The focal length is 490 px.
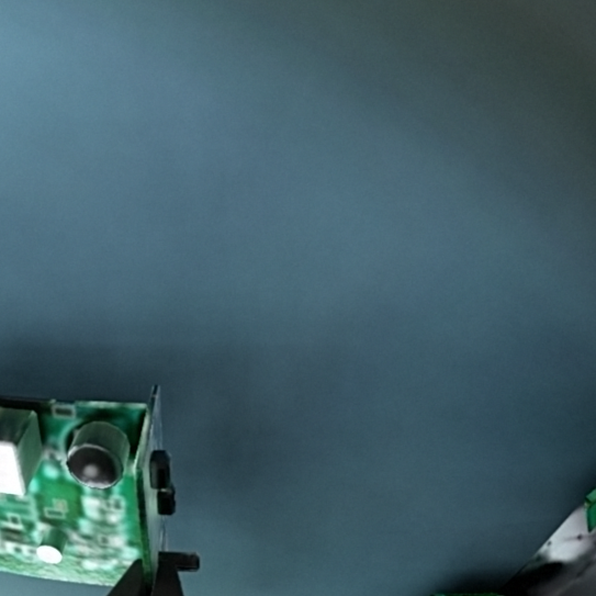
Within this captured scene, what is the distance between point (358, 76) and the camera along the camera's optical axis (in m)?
0.11

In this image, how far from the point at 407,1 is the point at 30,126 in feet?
0.33

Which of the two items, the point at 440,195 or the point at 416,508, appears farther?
the point at 416,508

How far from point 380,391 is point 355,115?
0.07 metres

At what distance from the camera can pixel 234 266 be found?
4.72 inches

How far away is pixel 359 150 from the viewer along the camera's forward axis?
11.7 cm

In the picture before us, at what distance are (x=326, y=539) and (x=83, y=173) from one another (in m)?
0.14

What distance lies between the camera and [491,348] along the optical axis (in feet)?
0.46

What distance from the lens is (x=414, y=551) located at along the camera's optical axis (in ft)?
0.53

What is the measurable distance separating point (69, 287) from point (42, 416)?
0.118 ft

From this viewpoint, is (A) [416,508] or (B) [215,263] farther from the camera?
(A) [416,508]

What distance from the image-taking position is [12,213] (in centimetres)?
10.6

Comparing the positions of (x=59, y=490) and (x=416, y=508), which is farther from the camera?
(x=416, y=508)

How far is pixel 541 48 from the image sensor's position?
11.7cm

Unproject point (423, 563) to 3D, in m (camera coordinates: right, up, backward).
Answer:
(0.050, -0.100, -0.166)

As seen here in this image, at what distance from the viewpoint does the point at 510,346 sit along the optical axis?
14.2cm

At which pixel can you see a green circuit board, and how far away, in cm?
[54, 514], 10.1 cm

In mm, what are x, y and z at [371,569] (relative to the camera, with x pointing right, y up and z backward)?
(30, -98, -162)
